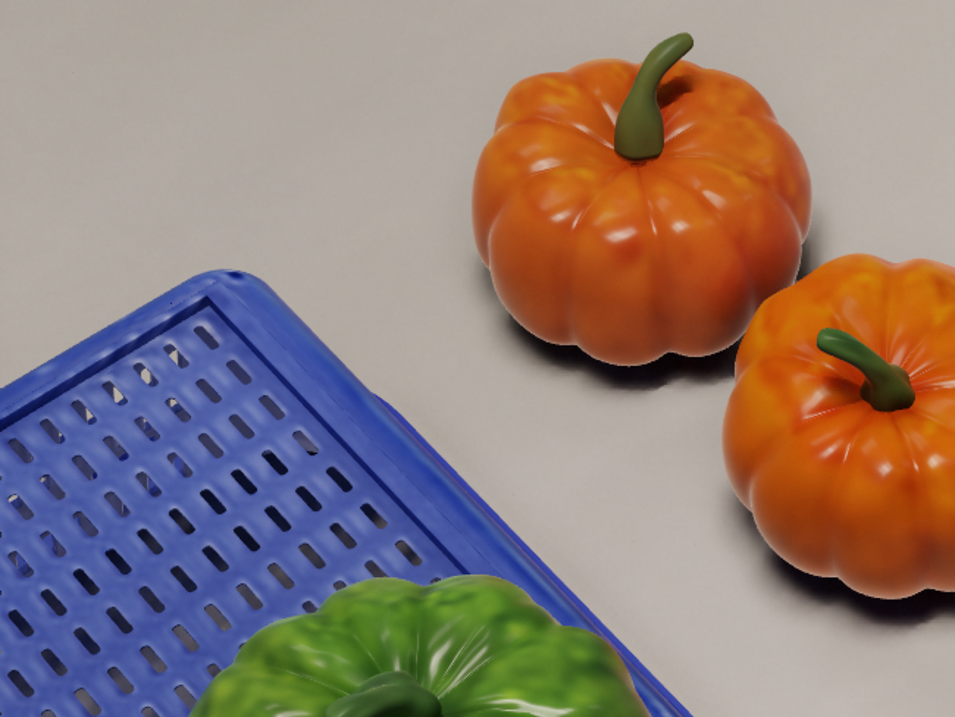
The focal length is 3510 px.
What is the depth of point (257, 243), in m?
0.89
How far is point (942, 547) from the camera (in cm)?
79.0
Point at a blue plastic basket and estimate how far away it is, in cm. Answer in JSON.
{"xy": [282, 398], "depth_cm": 72.4}
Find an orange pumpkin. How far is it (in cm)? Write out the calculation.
Pixel: (694, 181)
Edge pixels: (479, 255), (806, 162)
Size in pixels = sqrt((806 - 479)^2 + (255 - 162)^2) = 340 px
Real size ≈ 8.3 cm
Distance from the camera = focal length * real size / size in pixels = 3510 * 8.3 / 340 = 85.7 cm
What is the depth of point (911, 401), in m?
0.79
